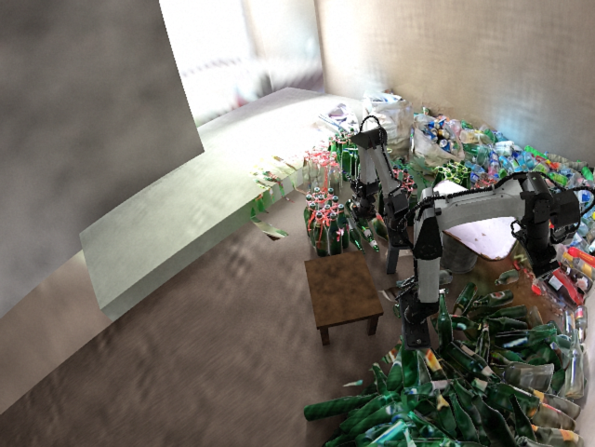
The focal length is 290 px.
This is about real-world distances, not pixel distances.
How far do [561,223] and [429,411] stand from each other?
2.131 ft

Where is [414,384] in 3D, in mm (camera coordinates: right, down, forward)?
(358, 492, 740)

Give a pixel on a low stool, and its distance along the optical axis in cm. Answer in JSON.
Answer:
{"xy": [354, 300], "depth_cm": 99.4}

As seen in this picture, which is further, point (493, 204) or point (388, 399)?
point (388, 399)

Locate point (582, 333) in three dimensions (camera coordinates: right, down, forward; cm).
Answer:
(121.1, 46.8, 72.7)

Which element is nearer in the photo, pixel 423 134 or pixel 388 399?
pixel 388 399

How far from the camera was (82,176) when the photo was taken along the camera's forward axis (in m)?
1.568

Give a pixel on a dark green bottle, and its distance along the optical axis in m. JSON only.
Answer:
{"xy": [496, 433], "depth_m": 0.501}

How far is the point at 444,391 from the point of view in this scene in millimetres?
666

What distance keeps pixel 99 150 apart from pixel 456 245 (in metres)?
2.179

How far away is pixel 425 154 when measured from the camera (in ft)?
5.541

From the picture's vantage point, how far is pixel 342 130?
1.806 metres

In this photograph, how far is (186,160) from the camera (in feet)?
7.003

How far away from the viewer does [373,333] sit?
108.1 centimetres

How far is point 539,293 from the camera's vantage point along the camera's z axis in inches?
40.15

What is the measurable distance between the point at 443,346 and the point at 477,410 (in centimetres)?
35.3

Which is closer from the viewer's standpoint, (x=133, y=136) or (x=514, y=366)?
(x=514, y=366)

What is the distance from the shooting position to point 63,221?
157.0 cm

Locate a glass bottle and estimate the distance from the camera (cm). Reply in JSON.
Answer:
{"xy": [514, 370], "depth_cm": 68.2}

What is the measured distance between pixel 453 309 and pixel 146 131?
2145mm
